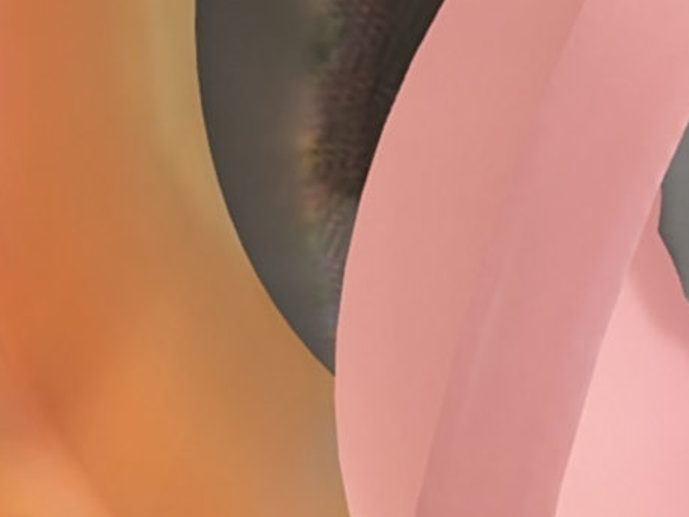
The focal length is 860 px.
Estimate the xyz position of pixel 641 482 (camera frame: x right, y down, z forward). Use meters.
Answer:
(0.064, 0.049, 0.177)

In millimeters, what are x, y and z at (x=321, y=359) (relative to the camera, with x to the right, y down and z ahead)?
(-6, 32, 274)

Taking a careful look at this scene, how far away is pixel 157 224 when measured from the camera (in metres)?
0.208

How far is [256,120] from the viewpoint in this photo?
0.241 m

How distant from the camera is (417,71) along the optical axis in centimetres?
12.4

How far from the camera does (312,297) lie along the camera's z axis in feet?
0.869

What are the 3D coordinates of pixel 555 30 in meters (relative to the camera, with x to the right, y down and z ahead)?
(0.021, -0.023, 0.086)

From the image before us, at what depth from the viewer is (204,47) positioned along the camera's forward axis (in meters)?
0.232

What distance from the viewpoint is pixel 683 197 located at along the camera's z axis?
117 mm

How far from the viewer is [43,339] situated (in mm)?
161

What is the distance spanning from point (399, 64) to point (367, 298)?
134mm

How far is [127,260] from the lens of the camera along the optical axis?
0.193 meters

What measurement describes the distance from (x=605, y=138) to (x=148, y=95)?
0.163 m

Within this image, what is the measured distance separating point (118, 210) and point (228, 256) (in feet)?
0.189

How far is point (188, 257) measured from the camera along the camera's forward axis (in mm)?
222
